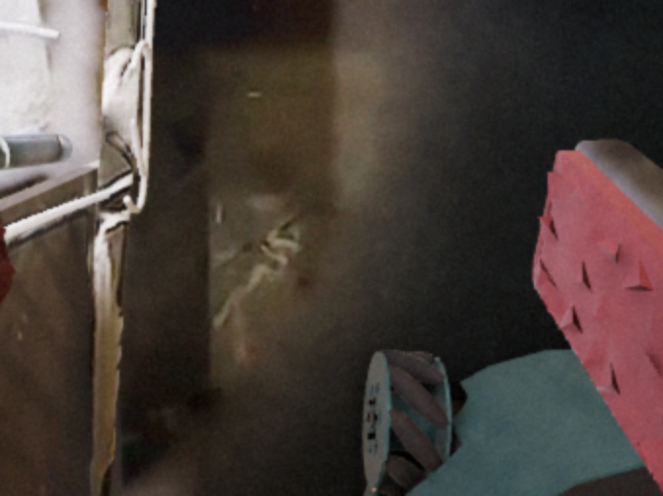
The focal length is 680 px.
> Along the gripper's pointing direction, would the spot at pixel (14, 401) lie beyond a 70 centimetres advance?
no
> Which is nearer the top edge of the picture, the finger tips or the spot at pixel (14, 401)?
The finger tips are nearer the top of the picture than the spot at pixel (14, 401).
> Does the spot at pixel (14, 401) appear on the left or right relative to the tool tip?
That's left.
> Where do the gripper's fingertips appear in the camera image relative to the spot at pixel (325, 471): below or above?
In the camera image, the gripper's fingertips are above the spot at pixel (325, 471).
